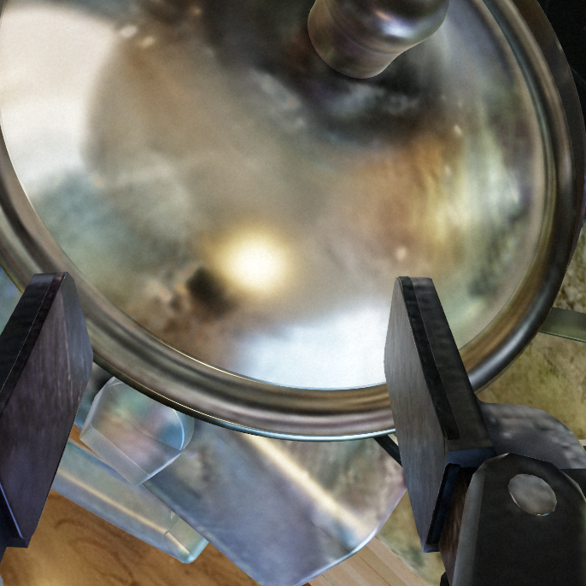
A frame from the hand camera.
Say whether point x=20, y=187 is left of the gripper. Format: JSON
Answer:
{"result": true}
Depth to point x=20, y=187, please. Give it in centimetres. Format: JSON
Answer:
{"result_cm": 19.4}
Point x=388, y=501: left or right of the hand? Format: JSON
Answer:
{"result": "right"}
